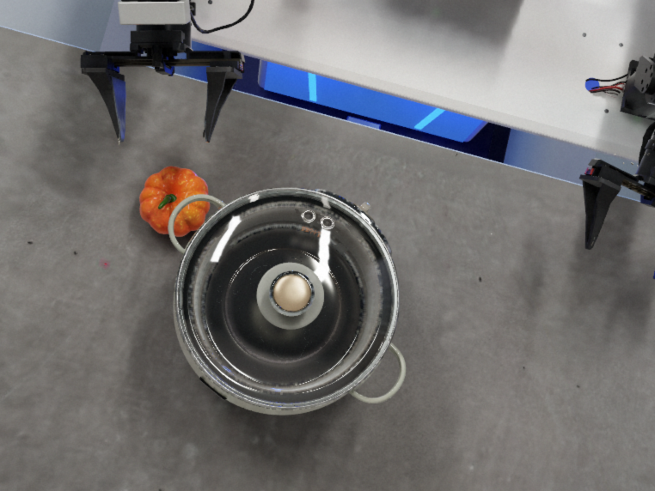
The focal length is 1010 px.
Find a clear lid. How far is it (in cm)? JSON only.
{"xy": [299, 341], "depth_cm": 103.9}
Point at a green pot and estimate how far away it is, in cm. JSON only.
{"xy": [222, 395], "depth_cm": 111.2}
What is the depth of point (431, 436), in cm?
120.7
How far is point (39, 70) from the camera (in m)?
1.197
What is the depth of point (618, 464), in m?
1.235
